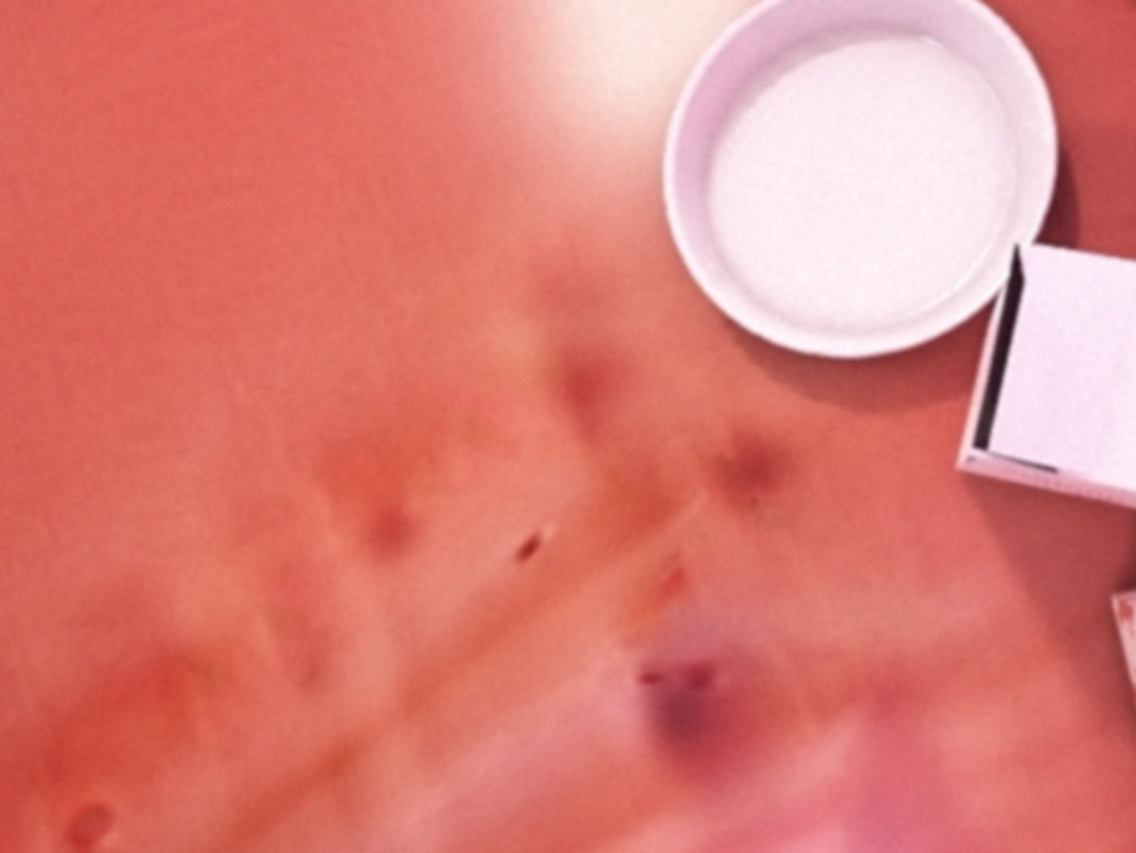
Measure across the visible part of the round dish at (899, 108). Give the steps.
Actual size ≈ 13.9 cm
Edge pixels: (663, 161), (1055, 161)
Apparent size = 1055 − 663 = 392 px
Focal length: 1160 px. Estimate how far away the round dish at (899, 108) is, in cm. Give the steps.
Distance from the camera = focal length × actual size / apparent size = 1160 × 13.9 / 392 = 41.1 cm
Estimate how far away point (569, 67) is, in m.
0.474
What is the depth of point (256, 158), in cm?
50.5
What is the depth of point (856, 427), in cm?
44.6
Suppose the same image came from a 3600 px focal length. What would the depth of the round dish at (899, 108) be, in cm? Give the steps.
Distance from the camera = focal length × actual size / apparent size = 3600 × 13.9 / 392 = 127.7 cm
